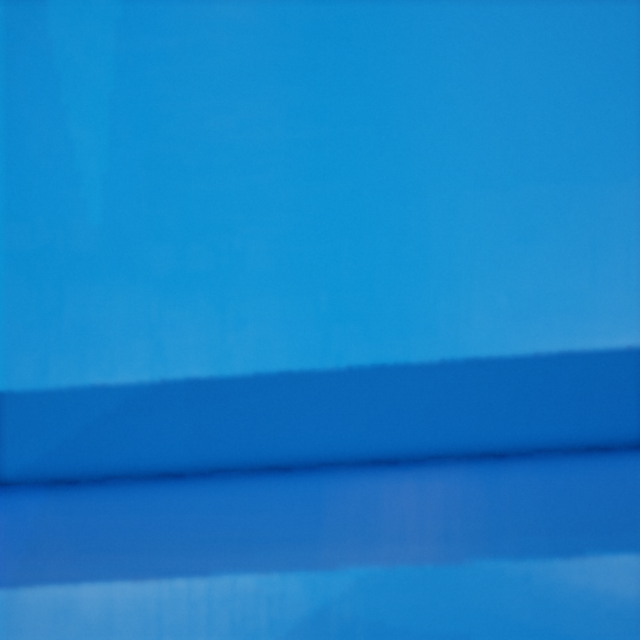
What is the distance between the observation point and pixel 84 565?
0.023 m

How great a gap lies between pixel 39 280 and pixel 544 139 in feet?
0.055

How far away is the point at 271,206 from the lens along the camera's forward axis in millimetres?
24

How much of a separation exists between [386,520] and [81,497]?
0.010 meters

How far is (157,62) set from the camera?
2.5 cm

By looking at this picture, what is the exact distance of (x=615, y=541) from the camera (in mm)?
22

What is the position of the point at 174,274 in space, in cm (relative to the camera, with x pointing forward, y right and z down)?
(2.4, -0.5, -0.1)

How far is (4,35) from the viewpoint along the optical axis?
0.026 metres

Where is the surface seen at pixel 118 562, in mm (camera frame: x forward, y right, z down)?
(23, -6, 7)

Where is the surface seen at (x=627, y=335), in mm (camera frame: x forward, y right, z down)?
(22, 9, 0)

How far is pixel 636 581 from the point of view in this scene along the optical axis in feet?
0.069

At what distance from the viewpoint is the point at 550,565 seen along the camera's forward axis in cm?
2.1

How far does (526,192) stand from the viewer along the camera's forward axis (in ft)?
0.076

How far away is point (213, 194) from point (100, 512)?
1.1cm

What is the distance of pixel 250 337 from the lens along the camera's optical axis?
2.3cm
